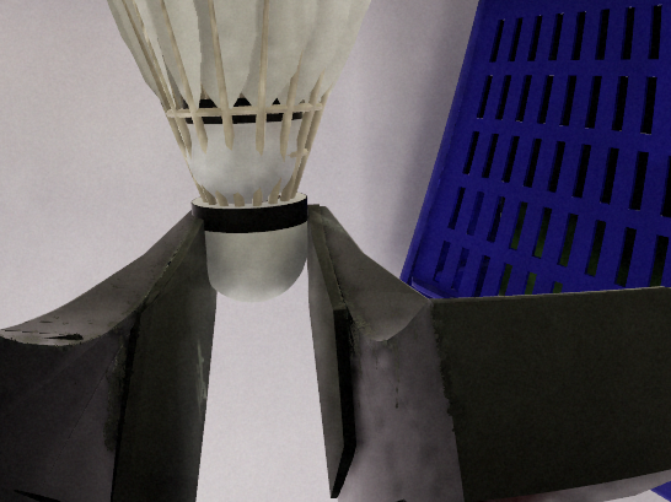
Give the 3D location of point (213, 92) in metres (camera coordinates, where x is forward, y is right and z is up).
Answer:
(0.119, -0.024, 0.031)

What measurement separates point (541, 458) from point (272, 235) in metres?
0.103

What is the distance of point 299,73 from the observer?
0.120 m

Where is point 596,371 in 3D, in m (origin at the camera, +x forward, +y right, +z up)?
(0.036, 0.016, -0.008)

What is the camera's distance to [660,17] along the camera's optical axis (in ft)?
0.840

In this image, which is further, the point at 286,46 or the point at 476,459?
the point at 286,46

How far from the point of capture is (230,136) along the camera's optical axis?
0.123 meters

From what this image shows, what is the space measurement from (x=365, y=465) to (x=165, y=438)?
0.136 ft

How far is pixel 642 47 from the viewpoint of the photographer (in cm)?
25.9

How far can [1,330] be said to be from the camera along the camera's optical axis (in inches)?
2.82

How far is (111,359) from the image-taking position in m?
0.073

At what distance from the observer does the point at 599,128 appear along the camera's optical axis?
283mm

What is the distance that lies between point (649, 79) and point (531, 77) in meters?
0.084

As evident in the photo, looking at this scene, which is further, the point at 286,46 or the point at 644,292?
the point at 286,46

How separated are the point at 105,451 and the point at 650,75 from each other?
274mm

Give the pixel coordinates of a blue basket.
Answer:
[459,222]

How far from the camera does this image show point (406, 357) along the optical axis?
4.6cm
